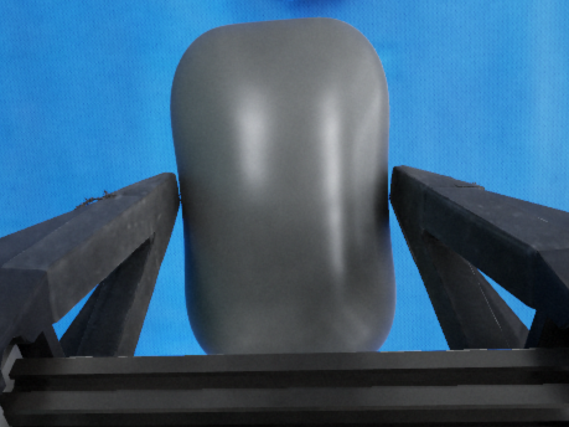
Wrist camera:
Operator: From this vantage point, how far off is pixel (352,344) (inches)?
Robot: It's about 6 in away.
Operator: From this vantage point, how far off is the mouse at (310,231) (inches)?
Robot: It's about 6 in away.
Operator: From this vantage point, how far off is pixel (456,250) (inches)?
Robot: It's about 5 in away.
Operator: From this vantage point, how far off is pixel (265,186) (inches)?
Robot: It's about 6 in away.
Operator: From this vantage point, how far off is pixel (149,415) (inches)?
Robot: It's about 3 in away.
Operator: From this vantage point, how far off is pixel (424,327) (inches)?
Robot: It's about 13 in away.
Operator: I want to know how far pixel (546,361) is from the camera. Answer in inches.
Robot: About 3 in.
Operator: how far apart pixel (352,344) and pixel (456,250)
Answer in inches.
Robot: That's roughly 2 in.
